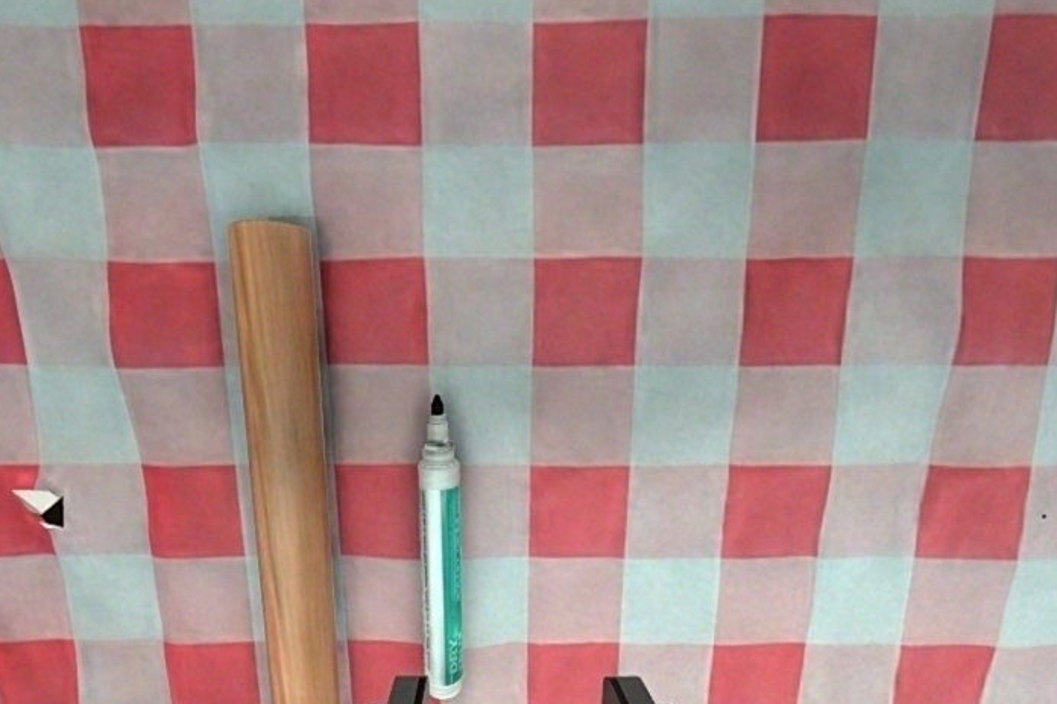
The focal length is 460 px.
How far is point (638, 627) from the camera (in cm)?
20.3
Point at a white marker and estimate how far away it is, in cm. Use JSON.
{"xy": [448, 577], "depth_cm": 18.2}
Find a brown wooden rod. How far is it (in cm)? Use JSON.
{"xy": [280, 399], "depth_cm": 16.0}
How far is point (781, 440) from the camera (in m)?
0.188
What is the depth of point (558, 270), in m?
0.172
